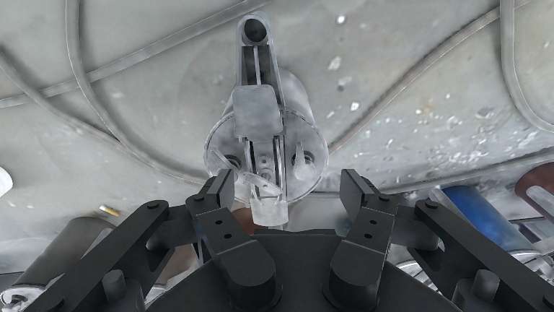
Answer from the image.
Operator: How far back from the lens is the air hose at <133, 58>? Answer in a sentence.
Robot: The air hose at <133, 58> appears at a camera distance of 283 mm.
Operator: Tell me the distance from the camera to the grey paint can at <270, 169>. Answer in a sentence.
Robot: The grey paint can at <270, 169> sits 200 mm from the camera.
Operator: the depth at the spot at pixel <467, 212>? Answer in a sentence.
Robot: The distance between the lens and the spot at pixel <467, 212> is 371 mm.
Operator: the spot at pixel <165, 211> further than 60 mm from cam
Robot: Yep.
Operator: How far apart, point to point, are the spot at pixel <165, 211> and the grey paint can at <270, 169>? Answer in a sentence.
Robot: The straight-line distance between the spot at pixel <165, 211> and the grey paint can at <270, 169> is 108 mm.
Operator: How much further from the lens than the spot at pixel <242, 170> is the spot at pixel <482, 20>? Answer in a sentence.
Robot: Behind the spot at pixel <242, 170>, at a greater camera distance, sits the spot at pixel <482, 20>, by 42 mm.
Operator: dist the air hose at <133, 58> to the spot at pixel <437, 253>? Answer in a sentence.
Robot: The actual distance between the air hose at <133, 58> and the spot at pixel <437, 253> is close to 341 mm.
